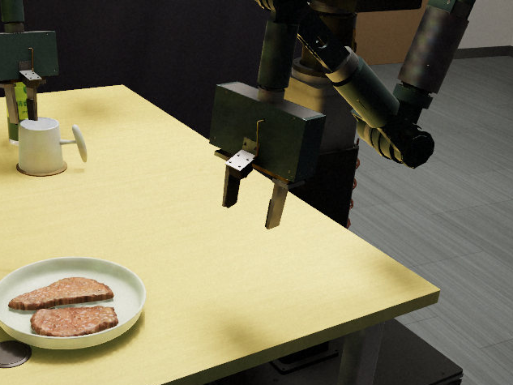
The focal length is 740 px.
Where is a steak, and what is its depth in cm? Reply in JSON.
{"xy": [58, 296], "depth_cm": 105.4}
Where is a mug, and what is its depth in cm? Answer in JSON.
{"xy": [46, 152], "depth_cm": 145.2}
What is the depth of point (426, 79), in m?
1.095
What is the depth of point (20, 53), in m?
1.378
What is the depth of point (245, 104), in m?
0.952
